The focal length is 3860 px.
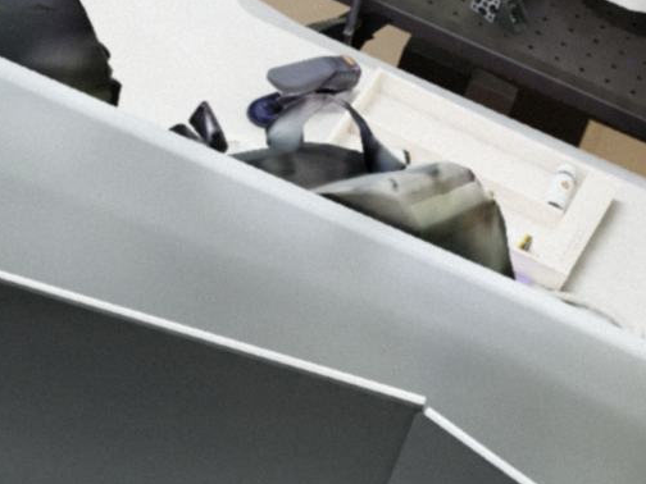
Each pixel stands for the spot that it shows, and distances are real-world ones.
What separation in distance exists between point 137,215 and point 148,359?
0.369m

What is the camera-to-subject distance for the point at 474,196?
336.5 centimetres

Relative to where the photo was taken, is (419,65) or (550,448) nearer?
(550,448)

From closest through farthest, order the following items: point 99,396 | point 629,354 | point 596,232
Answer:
1. point 99,396
2. point 629,354
3. point 596,232

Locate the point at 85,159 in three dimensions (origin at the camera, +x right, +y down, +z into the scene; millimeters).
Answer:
(-205, -71, 3324)

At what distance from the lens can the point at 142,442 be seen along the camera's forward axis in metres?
3.044

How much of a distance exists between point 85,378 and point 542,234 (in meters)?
1.064

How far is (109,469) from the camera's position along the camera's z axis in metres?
3.065

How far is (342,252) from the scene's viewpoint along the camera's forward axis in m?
3.286

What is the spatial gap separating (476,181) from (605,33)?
903 millimetres

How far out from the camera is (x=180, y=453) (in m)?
3.048

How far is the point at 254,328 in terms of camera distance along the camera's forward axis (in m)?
3.365

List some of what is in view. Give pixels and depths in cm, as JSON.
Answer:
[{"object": "white bottle", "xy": [560, 197], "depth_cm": 399.8}]

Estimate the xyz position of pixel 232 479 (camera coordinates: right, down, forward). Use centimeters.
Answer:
(-7.2, 18.8, 306.0)

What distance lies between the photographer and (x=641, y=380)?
3.256 metres

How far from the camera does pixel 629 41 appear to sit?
13.903 ft

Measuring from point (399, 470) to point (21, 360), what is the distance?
1.010 ft

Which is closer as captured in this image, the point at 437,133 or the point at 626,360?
the point at 626,360
